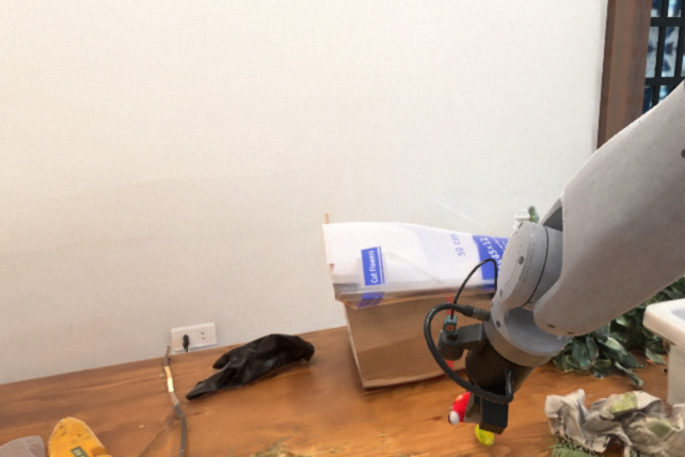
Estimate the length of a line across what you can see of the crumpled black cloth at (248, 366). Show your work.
Real span ≈ 6.3 cm
Opposite edges: (240, 345), (253, 380)
Span in pixels = √((253 - 240)² + (380 - 345)²) = 37 px
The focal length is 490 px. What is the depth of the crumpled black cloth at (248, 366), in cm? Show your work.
Distance from the camera = focal length × real span / span in pixels = 490 × 6.3 / 37 = 83.4 cm
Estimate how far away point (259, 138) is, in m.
1.437
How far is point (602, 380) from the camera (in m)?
0.785
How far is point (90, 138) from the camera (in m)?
1.311
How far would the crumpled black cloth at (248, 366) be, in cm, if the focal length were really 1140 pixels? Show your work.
Distance from the camera = focal length × real span / span in pixels = 1140 × 6.3 / 37 = 194.1 cm
